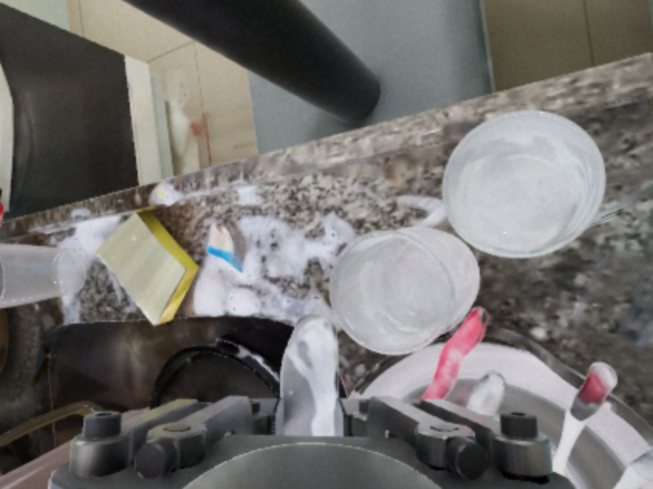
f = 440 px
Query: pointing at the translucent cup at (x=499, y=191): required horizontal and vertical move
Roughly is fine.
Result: right by 12 centimetres / up by 12 centimetres
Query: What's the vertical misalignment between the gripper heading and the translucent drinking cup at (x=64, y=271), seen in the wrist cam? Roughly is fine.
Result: up by 9 centimetres
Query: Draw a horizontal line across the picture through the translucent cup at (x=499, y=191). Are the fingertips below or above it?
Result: below
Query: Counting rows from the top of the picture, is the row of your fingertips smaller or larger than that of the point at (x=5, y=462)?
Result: smaller
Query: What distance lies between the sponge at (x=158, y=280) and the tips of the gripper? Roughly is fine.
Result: 28 centimetres
